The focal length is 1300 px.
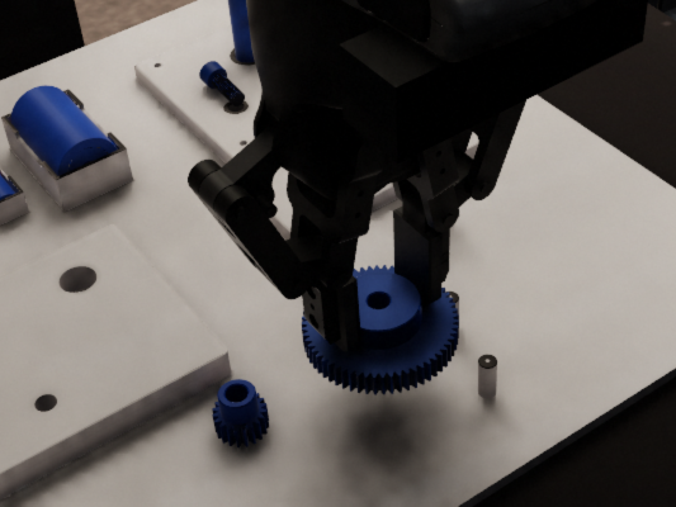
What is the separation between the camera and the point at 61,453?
0.517m

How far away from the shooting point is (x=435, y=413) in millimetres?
529

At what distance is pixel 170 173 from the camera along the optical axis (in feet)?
2.154

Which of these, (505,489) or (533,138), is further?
(533,138)

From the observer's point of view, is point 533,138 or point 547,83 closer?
point 547,83

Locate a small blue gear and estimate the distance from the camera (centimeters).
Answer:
(249, 413), 51.6 centimeters

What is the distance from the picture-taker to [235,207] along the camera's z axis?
0.414 metres

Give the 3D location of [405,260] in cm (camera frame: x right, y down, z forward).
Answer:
(2.6, 0.3, 51.1)

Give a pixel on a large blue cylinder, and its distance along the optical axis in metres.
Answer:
(69, 132), 0.632 metres

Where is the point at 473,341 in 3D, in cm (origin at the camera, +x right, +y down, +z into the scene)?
(5.8, 3.8, 55.8)

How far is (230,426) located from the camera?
0.517m

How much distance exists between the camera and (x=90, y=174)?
2.086 ft

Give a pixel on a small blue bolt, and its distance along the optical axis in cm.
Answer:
(222, 84), 68.0 cm

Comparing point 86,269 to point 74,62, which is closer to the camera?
point 86,269

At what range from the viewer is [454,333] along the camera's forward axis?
507mm

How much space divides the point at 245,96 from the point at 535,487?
0.919 ft

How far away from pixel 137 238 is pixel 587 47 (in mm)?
308

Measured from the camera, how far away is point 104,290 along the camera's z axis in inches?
22.66

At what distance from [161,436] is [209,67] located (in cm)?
23.2

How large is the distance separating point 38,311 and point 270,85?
20.8 cm
